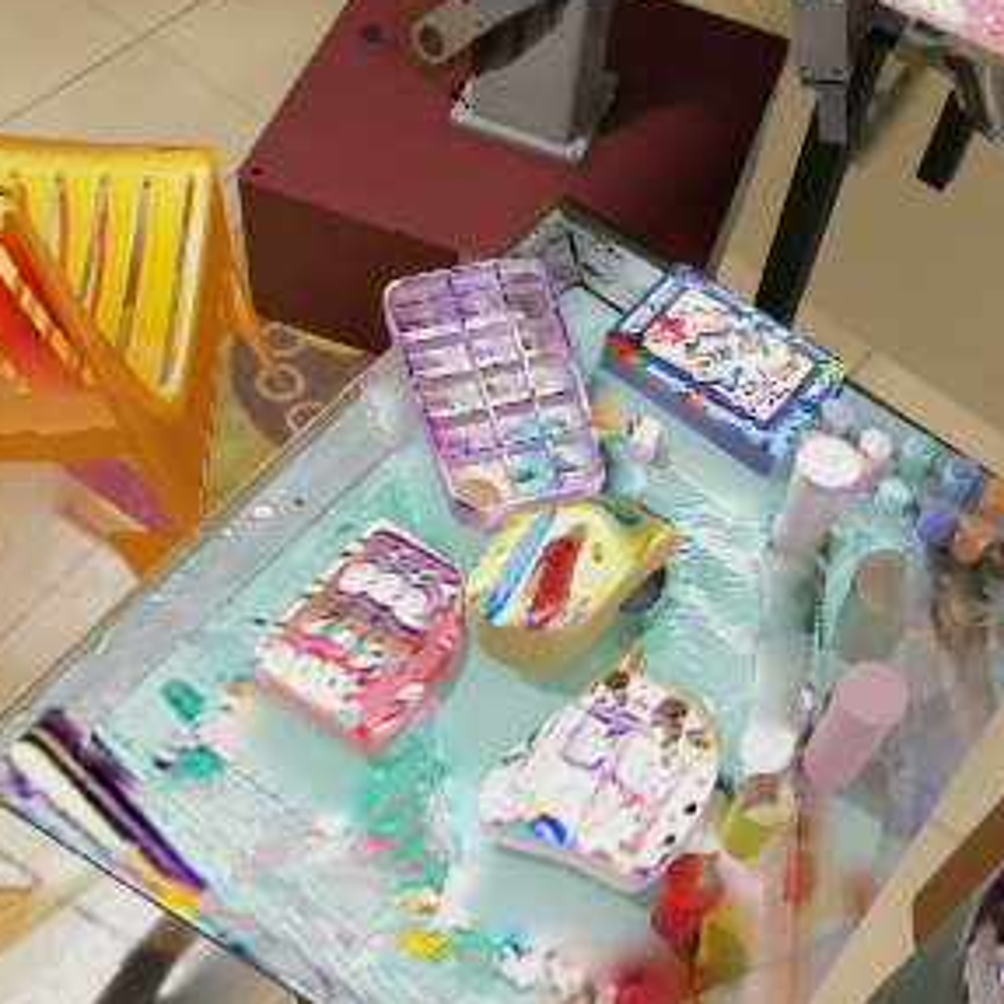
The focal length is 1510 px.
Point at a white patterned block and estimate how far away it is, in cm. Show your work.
Location: (624, 827)
Opposite edges: (570, 863), (639, 674)
Apparent size = √((639 - 570)² + (863 - 674)²) = 201 px
Actual size ≈ 16.2 cm
Depth = focal length · actual size / apparent size = 1510 · 16.2 / 201 = 121.7 cm
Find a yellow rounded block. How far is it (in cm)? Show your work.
Location: (543, 596)
Opposite edges: (479, 650), (629, 500)
Apparent size = √((629 - 479)² + (650 - 500)²) = 212 px
Actual size ≈ 17.9 cm
Depth = focal length · actual size / apparent size = 1510 · 17.9 / 212 = 127.5 cm
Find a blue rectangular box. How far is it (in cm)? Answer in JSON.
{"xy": [666, 334], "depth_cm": 141.0}
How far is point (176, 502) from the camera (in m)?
1.461
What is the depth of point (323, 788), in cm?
116.0
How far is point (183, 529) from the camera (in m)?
1.446
